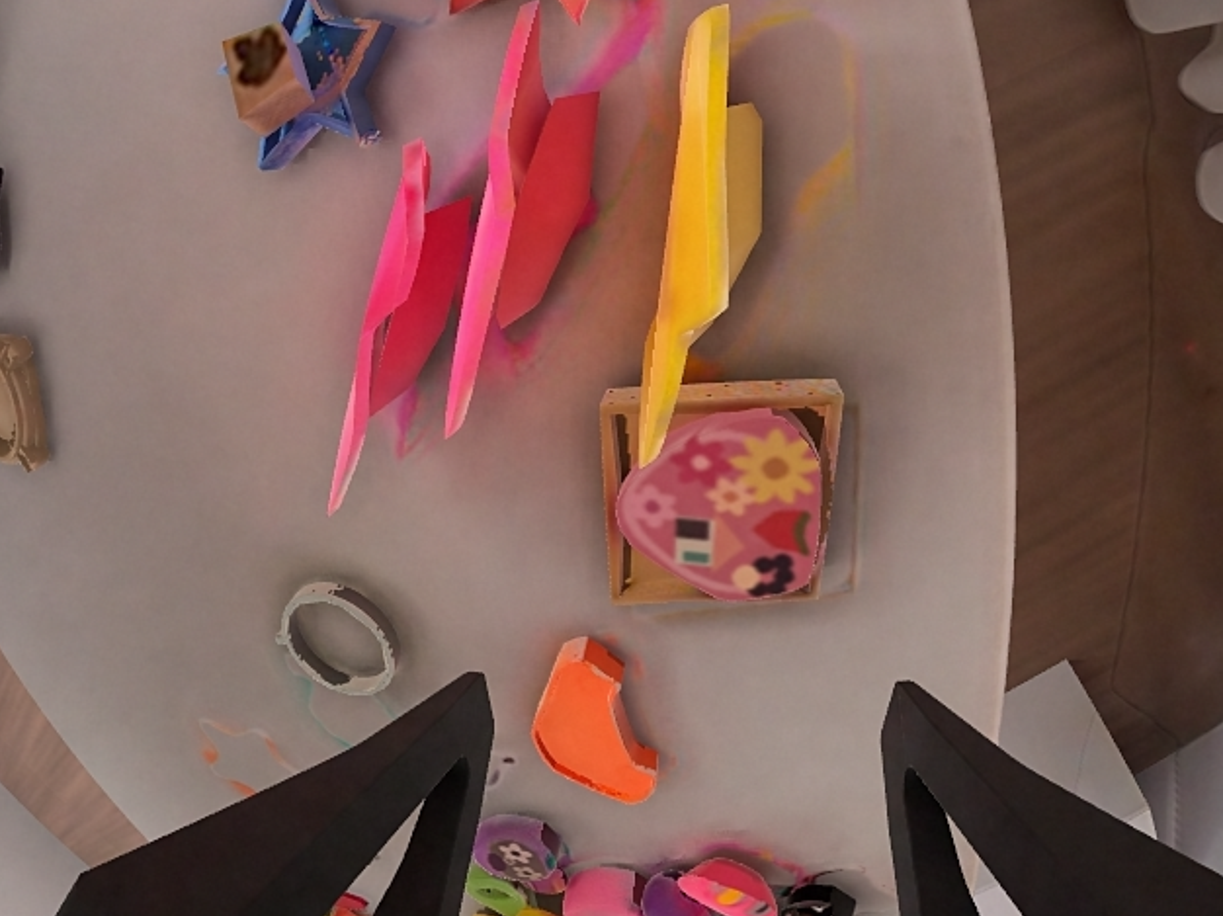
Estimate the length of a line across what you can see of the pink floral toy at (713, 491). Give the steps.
Physical size: about 5.4 cm
Edges: (603, 494), (831, 489)
Size in pixels = sqrt((831 - 603)^2 + (494 - 489)^2) = 228 px
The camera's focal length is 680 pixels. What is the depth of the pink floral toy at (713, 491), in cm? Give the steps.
Depth = focal length * physical size / size in pixels = 680 * 5.4 / 228 = 16.1 cm
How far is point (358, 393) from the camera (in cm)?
12.8
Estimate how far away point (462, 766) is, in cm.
9.9
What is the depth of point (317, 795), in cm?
6.2
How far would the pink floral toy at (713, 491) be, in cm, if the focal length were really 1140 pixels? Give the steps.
Depth = focal length * physical size / size in pixels = 1140 * 5.4 / 228 = 27.0 cm
